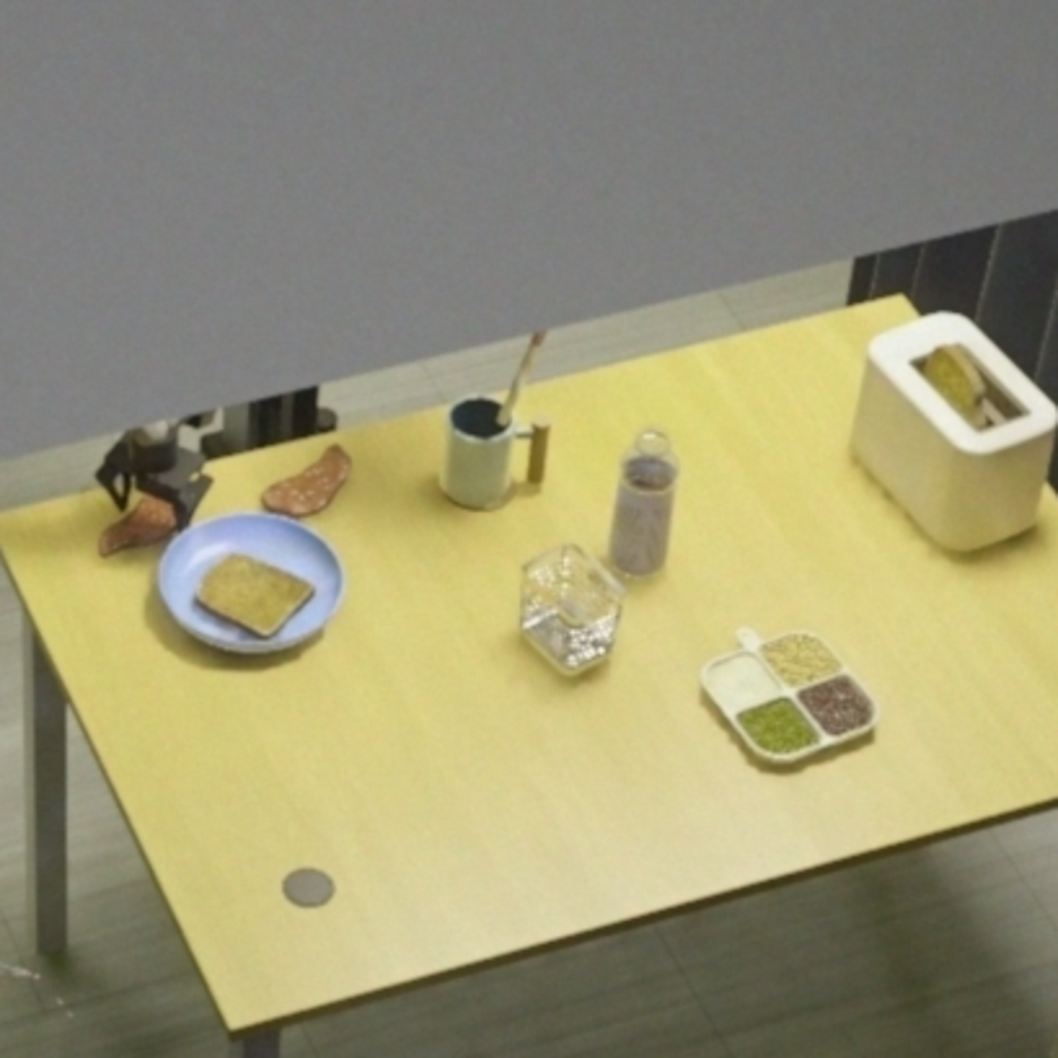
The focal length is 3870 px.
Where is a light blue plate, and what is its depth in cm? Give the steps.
Position in the image: (270, 539)
Edge pixels: (158, 582), (344, 582)
Apparent span = 344 - 158 = 186 px
True span ~ 21.0 cm
Depth = focal length * true span / apparent span = 3870 * 21.0 / 186 = 436.9 cm
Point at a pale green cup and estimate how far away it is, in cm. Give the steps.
Position in the image: (461, 479)
Edge pixels: (442, 447), (548, 454)
Apparent span = sqrt((548 - 442)**2 + (454 - 447)**2) = 106 px
True span ~ 12.5 cm
Depth = focal length * true span / apparent span = 3870 * 12.5 / 106 = 456.4 cm
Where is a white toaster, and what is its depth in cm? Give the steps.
Position in the image: (1004, 459)
Edge pixels: (869, 348), (1036, 515)
Apparent span = sqrt((1036 - 869)**2 + (515 - 348)**2) = 236 px
True span ~ 27.3 cm
Depth = focal length * true span / apparent span = 3870 * 27.3 / 236 = 447.7 cm
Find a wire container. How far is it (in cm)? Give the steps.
Position in the image: (570, 645)
Edge pixels: (525, 562), (612, 650)
Apparent span = sqrt((612 - 525)**2 + (650 - 562)**2) = 124 px
True span ~ 13.9 cm
Depth = focal length * true span / apparent span = 3870 * 13.9 / 124 = 433.8 cm
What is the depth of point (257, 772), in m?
4.211
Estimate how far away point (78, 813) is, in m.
5.133
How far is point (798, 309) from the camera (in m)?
5.880
